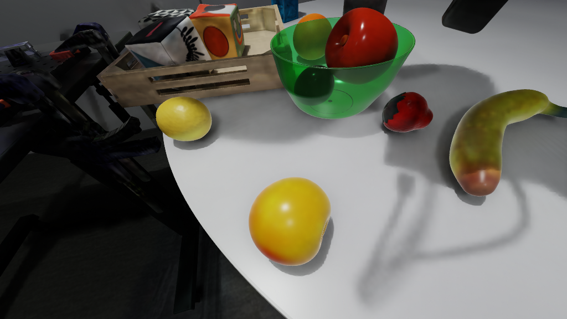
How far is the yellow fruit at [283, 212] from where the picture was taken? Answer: The distance between the lens and the yellow fruit at [283, 212] is 4.4 inches.
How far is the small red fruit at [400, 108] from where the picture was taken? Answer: The small red fruit at [400, 108] has a depth from the camera of 7.7 inches.
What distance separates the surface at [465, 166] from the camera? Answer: The distance from the camera to the surface at [465, 166] is 6.2 inches.
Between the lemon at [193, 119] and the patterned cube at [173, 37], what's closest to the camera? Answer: Measured from the camera, the closer of the lemon at [193, 119] and the patterned cube at [173, 37] is the lemon.
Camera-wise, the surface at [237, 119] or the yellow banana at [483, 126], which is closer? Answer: Weighing the surface at [237, 119] against the yellow banana at [483, 126] for camera distance, the nearer is the yellow banana at [483, 126].
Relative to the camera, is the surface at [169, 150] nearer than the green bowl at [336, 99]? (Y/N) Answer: N
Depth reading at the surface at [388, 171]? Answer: Measured from the camera, the surface at [388, 171] is 7.5 inches away.
